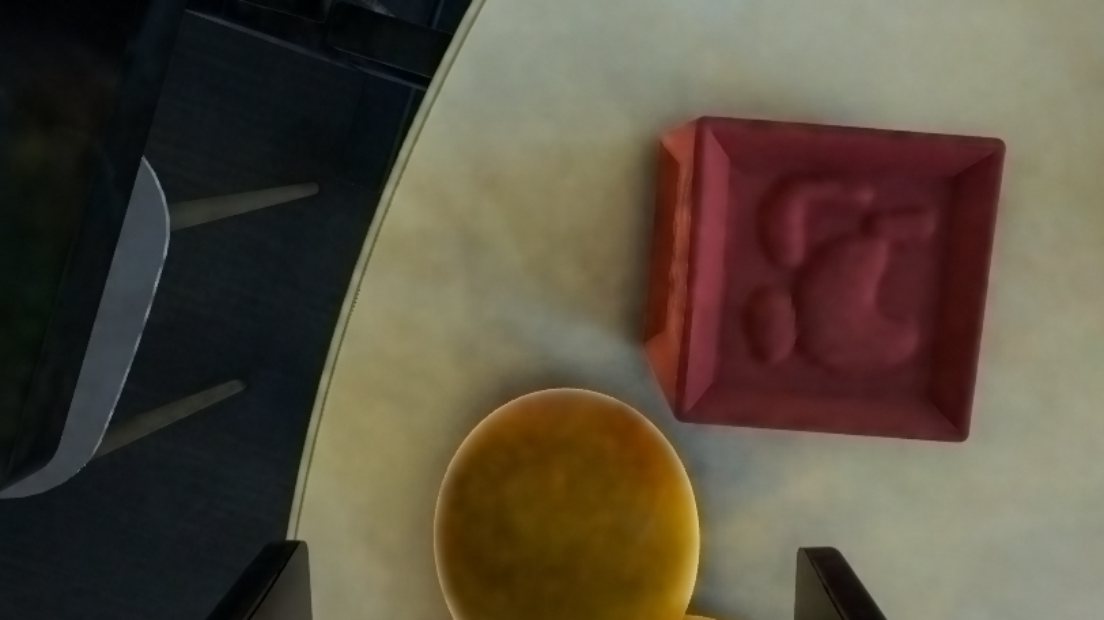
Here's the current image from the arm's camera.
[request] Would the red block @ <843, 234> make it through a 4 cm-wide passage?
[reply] No
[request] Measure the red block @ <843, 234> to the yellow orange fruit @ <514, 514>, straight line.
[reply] Just about 7.9 cm.
